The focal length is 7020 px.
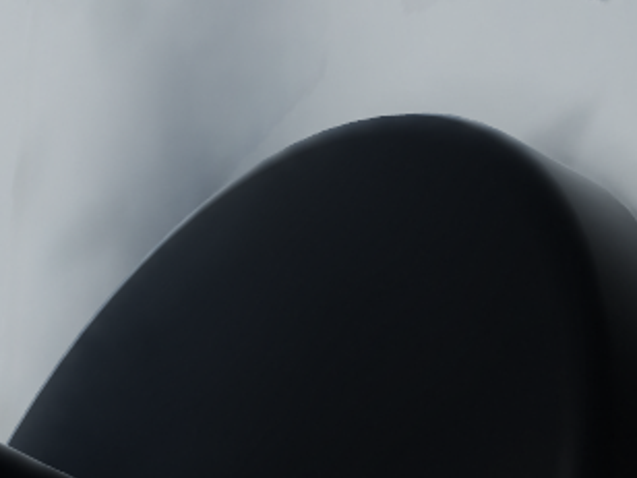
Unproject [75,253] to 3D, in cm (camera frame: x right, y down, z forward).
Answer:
(-2.7, 0.2, 76.8)

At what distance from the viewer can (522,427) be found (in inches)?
25.66

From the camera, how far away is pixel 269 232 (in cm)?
70.1

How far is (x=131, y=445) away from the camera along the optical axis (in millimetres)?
700

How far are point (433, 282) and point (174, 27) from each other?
0.347ft

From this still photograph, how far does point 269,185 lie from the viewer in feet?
2.322

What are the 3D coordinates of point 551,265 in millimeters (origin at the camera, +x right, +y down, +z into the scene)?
(22, 3, 662)

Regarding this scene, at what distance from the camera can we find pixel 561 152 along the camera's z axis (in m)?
0.697

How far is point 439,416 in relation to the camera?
660 mm

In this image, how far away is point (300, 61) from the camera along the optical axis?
74.6cm

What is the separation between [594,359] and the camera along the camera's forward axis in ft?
2.139

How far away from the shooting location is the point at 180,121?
761 mm

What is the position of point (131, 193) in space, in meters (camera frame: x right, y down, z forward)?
(-0.020, -0.005, 0.763)
